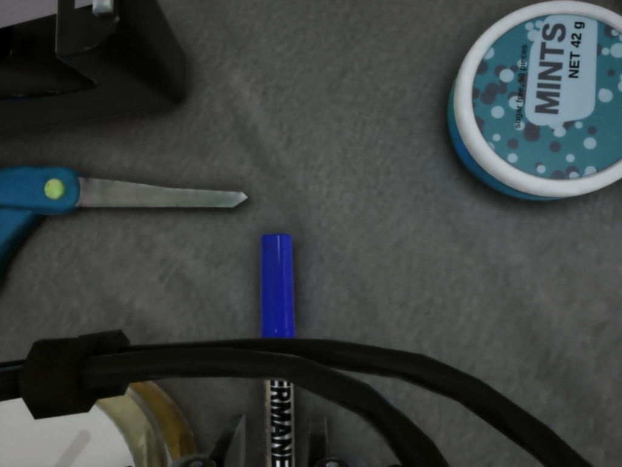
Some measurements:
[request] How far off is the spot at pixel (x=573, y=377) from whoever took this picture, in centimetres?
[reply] Roughly 15.6 cm
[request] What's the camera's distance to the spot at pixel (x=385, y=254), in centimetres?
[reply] Roughly 16.8 cm
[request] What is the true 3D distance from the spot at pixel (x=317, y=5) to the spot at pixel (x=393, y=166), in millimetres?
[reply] Roughly 87 mm
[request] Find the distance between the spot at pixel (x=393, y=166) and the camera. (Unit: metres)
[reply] Roughly 0.170 m
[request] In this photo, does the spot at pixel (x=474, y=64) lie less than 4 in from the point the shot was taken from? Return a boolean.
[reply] False
